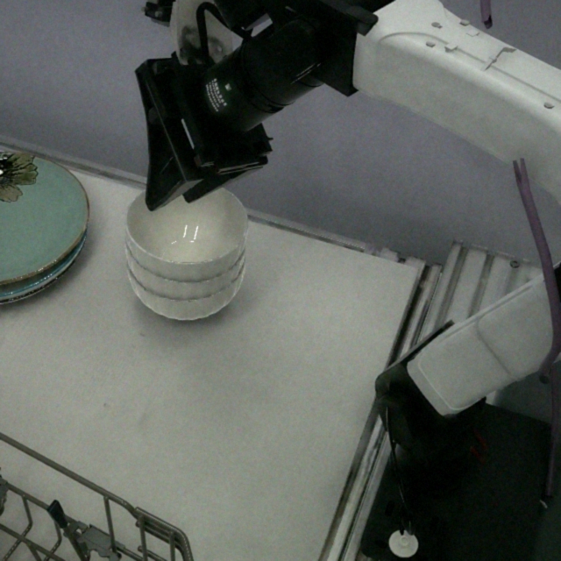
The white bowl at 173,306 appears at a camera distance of 93 cm.
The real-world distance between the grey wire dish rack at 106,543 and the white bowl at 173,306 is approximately 26 cm.
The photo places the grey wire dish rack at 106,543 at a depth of 74 cm.
